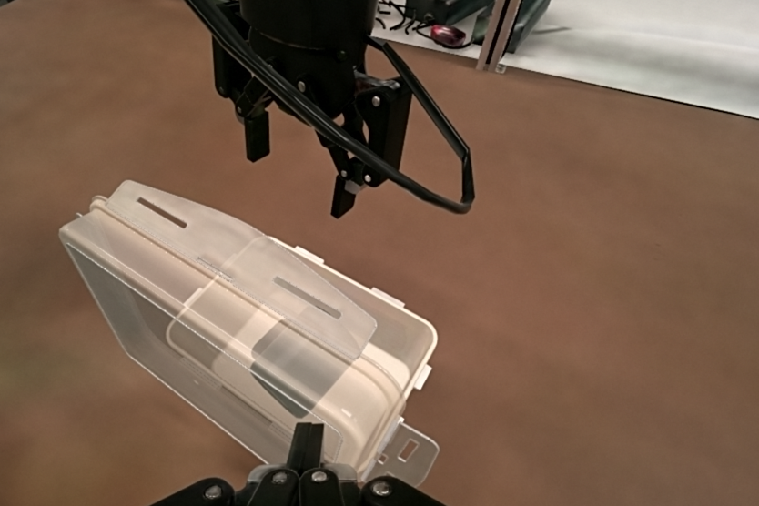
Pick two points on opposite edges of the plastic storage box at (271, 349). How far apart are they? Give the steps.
Actual span ≈ 20.6 cm
Endpoints: (58, 234), (403, 420)
Span in pixels = sqrt((403 - 58)^2 + (420 - 234)^2) = 392 px
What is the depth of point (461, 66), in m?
0.75
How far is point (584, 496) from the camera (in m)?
0.35
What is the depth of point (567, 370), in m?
0.42
